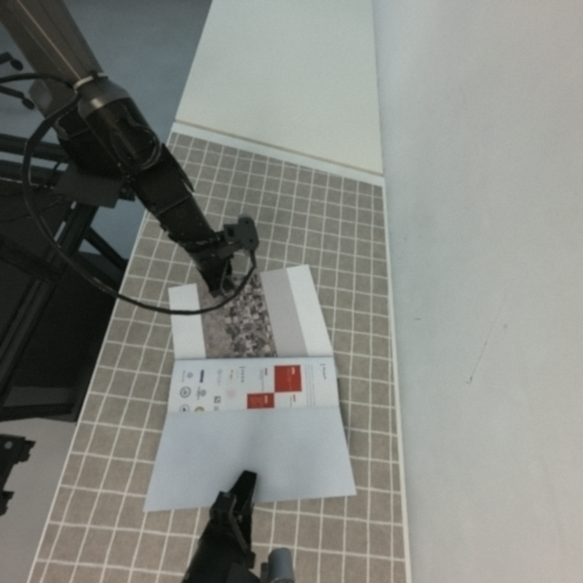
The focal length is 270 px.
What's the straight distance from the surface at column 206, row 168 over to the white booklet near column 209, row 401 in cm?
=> 52.4 centimetres
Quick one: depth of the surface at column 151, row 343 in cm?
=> 49.9 centimetres
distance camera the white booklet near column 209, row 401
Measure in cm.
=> 45.8 centimetres
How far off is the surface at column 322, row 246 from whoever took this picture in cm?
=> 61.1 centimetres
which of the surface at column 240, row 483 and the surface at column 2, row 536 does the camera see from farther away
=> the surface at column 2, row 536
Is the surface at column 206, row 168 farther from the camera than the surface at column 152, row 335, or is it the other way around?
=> the surface at column 206, row 168
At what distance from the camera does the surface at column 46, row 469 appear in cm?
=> 101.4 centimetres
